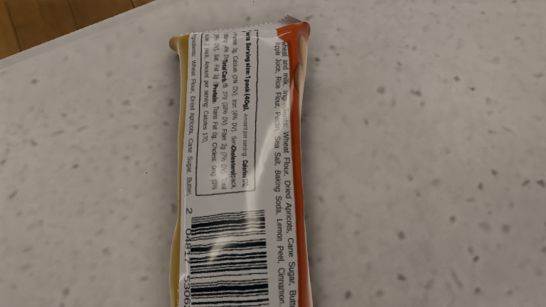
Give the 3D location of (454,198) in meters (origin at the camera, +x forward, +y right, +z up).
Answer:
(0.211, 0.061, -0.015)

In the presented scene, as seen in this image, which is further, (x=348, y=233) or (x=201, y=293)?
(x=348, y=233)

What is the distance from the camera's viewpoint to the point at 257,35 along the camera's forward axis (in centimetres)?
20.5

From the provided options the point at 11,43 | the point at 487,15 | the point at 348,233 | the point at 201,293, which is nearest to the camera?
the point at 201,293

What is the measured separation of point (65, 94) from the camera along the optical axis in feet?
0.751

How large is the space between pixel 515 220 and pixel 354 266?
56 mm

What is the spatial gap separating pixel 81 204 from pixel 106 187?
0.010m

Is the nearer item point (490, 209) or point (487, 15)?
point (490, 209)

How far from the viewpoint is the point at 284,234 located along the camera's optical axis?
18.4cm

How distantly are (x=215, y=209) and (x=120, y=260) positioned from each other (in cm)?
4.5

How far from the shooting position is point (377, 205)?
8.33 inches

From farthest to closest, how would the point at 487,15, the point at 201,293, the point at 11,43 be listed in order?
1. the point at 11,43
2. the point at 487,15
3. the point at 201,293

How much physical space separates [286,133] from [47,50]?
4.03 inches

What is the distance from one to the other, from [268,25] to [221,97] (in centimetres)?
3.8

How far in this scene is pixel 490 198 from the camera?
0.690 feet

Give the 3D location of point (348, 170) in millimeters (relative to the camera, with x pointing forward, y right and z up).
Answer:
(215, 26, -6)

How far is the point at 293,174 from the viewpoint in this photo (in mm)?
189

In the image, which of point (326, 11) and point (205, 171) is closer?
point (205, 171)

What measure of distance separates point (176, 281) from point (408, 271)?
0.246 feet

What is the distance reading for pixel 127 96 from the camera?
0.747 ft

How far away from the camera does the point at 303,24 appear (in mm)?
212

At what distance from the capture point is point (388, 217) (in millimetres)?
210

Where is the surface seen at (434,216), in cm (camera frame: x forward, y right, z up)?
(20.9, 5.4, -2.1)
